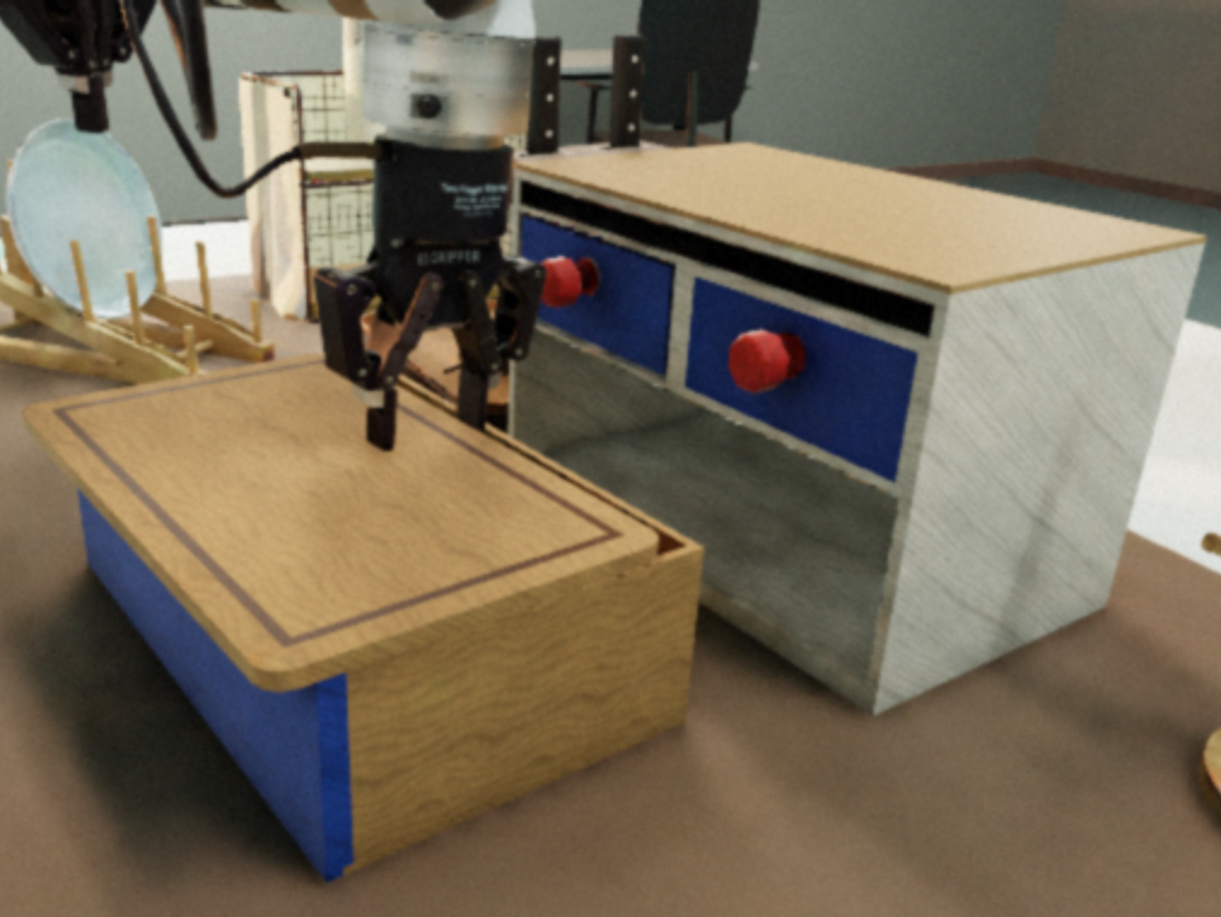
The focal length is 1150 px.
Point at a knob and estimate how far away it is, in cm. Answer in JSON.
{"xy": [565, 271], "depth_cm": 75.0}
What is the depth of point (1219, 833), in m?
0.56
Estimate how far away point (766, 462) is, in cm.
91.3
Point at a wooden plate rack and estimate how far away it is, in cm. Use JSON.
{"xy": [199, 329], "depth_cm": 113.7}
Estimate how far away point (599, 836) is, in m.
0.55
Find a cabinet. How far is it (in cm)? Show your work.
Location: (862, 524)
Edge pixels: (509, 368), (1135, 495)
Apparent size = sqrt((1135 - 509)^2 + (495 - 368)^2) = 639 px
True size: about 43.5 cm
Distance = focal length * true size / apparent size = 1150 * 43.5 / 639 = 78.3 cm
